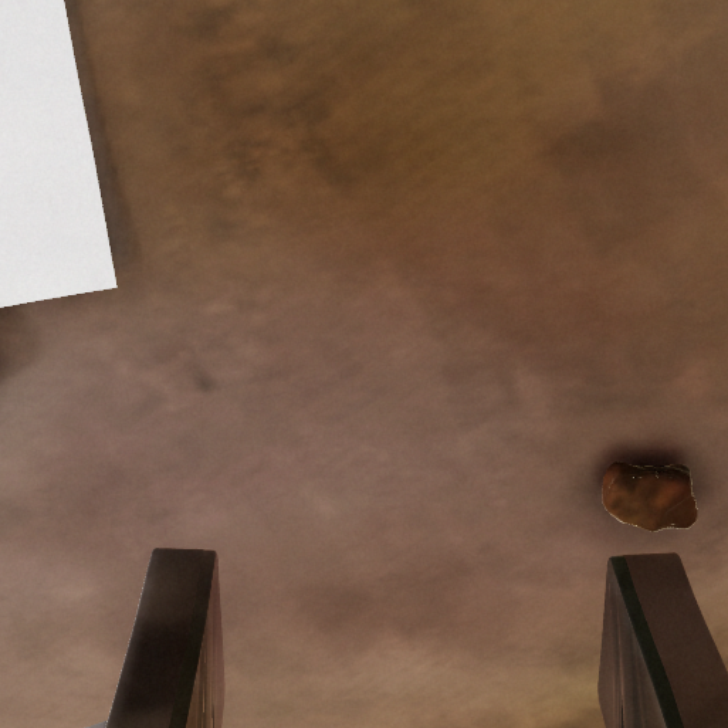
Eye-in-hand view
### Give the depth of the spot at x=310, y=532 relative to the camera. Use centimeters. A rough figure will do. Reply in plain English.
The spot at x=310, y=532 sits 22 centimetres from the camera.

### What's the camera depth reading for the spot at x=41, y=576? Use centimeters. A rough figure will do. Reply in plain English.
From the lens, the spot at x=41, y=576 is about 23 centimetres away.

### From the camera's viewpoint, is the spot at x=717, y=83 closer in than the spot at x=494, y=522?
Yes.

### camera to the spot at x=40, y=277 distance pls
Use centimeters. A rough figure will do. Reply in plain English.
The image puts the spot at x=40, y=277 at a depth of 19 centimetres.

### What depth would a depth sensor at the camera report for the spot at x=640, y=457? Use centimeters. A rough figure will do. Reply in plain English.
Measured from the camera, the spot at x=640, y=457 is 22 centimetres away.

